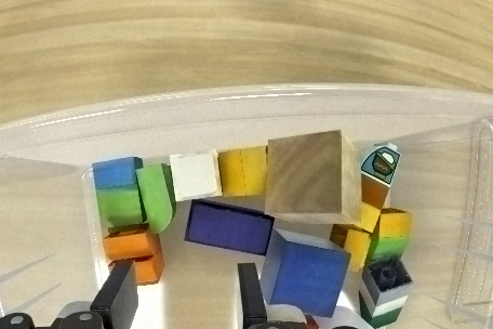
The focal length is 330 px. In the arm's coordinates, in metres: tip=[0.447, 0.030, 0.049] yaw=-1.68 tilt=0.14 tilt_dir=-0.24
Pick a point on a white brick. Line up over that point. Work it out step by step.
White brick: at (199, 176)
Where the gripper would land: (196, 231)
Gap right in the image ~ 0.003 m
Gap up in the image ~ 0.041 m
Image right, in the arm's axes = (cos(yaw), sin(yaw)) = (cos(-1.68), sin(-1.68)) = (-0.109, -0.994)
Image up, in the arm's axes = (-sin(yaw), cos(yaw)) = (0.994, -0.109)
Move = gap right * image right + gap up * image up = 0.003 * (-0.109, -0.994) + 0.041 * (0.994, -0.109) = (0.040, -0.007) m
New position = tip + move = (0.447, 0.030) + (0.040, -0.007) = (0.487, 0.023) m
Distance to move = sqrt(0.040**2 + (-0.007)**2) = 0.041 m
Already lined up (within 0.02 m)? 0.041 >= 0.02, so no
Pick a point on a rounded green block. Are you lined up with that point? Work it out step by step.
Rounded green block: at (165, 210)
Where the gripper would land: (196, 231)
Gap right in the image ~ -0.022 m
Gap up in the image ~ 0.017 m
Image right, in the arm's axes = (cos(yaw), sin(yaw)) = (cos(-1.68), sin(-1.68)) = (-0.109, -0.994)
Image up, in the arm's axes = (-sin(yaw), cos(yaw)) = (0.994, -0.109)
Move = gap right * image right + gap up * image up = -0.022 * (-0.109, -0.994) + 0.017 * (0.994, -0.109) = (0.019, 0.020) m
New position = tip + move = (0.447, 0.030) + (0.019, 0.020) = (0.466, 0.050) m
Distance to move = sqrt(0.019**2 + 0.020**2) = 0.028 m
Lined up (within 0.02 m)? 0.028 >= 0.02, so no
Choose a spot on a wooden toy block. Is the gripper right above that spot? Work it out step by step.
Wooden toy block: at (333, 192)
Where the gripper would land: (196, 231)
Gap right in the image ~ 0.079 m
Gap up in the image ~ 0.034 m
Image right, in the arm's axes = (cos(yaw), sin(yaw)) = (cos(-1.68), sin(-1.68)) = (-0.109, -0.994)
Image up, in the arm's axes = (-sin(yaw), cos(yaw)) = (0.994, -0.109)
Move = gap right * image right + gap up * image up = 0.079 * (-0.109, -0.994) + 0.034 * (0.994, -0.109) = (0.025, -0.082) m
New position = tip + move = (0.447, 0.030) + (0.025, -0.082) = (0.472, -0.052) m
Distance to move = sqrt(0.025**2 + (-0.082)**2) = 0.086 m
Lined up (within 0.02 m)? 0.086 >= 0.02, so no
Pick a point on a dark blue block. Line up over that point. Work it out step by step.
Dark blue block: at (255, 228)
Where the gripper would land: (196, 231)
Gap right in the image ~ 0.043 m
Gap up in the image ~ 0.003 m
Image right, in the arm's axes = (cos(yaw), sin(yaw)) = (cos(-1.68), sin(-1.68)) = (-0.109, -0.994)
Image up, in the arm's axes = (-sin(yaw), cos(yaw)) = (0.994, -0.109)
Move = gap right * image right + gap up * image up = 0.043 * (-0.109, -0.994) + 0.003 * (0.994, -0.109) = (-0.002, -0.043) m
New position = tip + move = (0.447, 0.030) + (-0.002, -0.043) = (0.445, -0.013) m
Distance to move = sqrt((-0.002)**2 + (-0.043)**2) = 0.043 m
Already lined up (within 0.02 m)? 0.043 >= 0.02, so no
